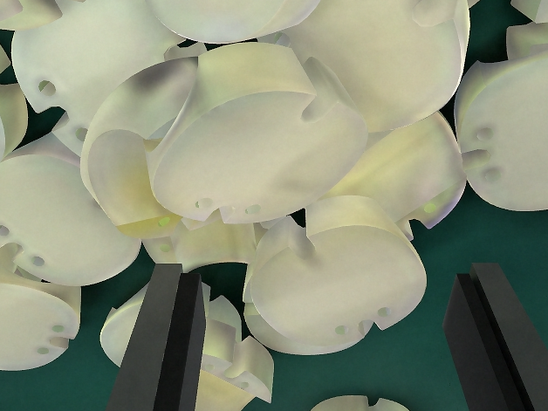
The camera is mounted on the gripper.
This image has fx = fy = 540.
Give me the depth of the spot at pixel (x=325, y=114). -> 64 millimeters
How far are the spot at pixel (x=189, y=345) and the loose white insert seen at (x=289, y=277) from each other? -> 20 millimeters
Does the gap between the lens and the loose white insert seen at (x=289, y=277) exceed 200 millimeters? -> nope
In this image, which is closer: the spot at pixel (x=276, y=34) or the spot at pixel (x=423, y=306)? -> the spot at pixel (x=276, y=34)
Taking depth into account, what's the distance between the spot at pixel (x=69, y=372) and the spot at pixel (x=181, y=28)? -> 95 millimeters
